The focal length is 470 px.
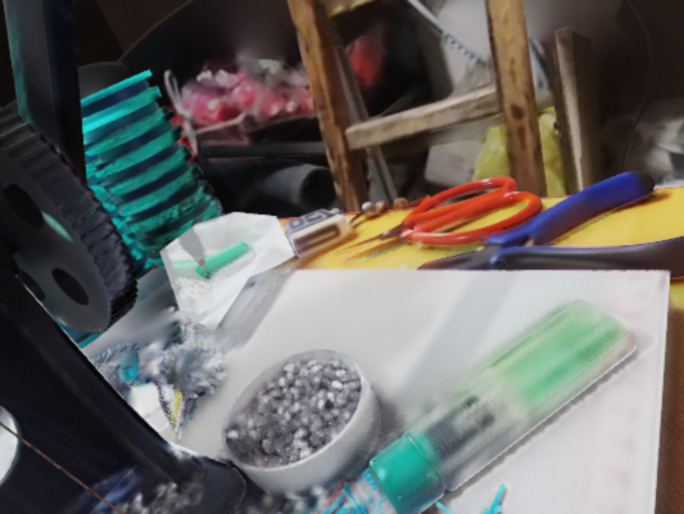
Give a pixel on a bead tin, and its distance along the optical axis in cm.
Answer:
(359,433), 14.1 cm

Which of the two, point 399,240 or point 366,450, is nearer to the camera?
point 366,450

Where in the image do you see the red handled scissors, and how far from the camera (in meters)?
(426, 215), 0.290 meters

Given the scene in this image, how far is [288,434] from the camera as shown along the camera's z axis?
5.90 inches

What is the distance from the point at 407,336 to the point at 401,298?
27mm

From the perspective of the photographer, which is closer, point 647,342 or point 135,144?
point 647,342

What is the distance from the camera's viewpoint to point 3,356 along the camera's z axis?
13.6 centimetres

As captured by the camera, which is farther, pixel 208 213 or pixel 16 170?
pixel 208 213

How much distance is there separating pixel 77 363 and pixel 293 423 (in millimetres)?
70

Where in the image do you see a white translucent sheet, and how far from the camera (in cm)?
[259, 230], 31.3 cm

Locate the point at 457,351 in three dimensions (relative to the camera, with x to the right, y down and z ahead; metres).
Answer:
(0.041, 0.034, 0.170)

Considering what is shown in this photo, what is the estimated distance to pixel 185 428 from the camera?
186mm

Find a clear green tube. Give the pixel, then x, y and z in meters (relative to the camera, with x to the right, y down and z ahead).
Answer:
(457, 436), at (0.031, 0.048, 0.128)

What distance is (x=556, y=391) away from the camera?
130mm

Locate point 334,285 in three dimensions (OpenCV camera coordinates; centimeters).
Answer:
(-0.4, 1.5, 24.2)

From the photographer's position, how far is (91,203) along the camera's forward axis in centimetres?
11.8

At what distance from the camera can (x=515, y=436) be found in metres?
0.128

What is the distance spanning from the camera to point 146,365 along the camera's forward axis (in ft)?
0.787

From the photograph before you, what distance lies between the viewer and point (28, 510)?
0.452 ft

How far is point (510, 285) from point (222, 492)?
0.427 feet

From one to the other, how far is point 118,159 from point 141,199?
3.2 cm
